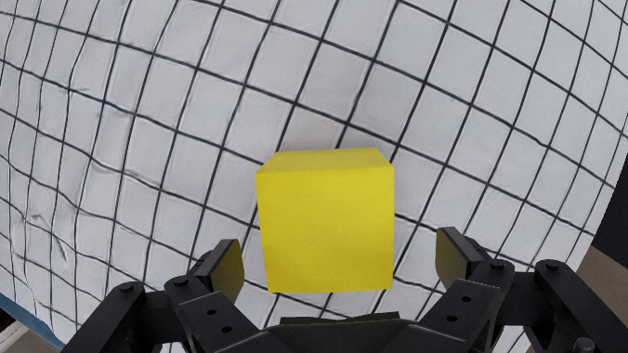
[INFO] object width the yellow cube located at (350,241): 7cm
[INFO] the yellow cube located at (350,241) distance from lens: 18cm
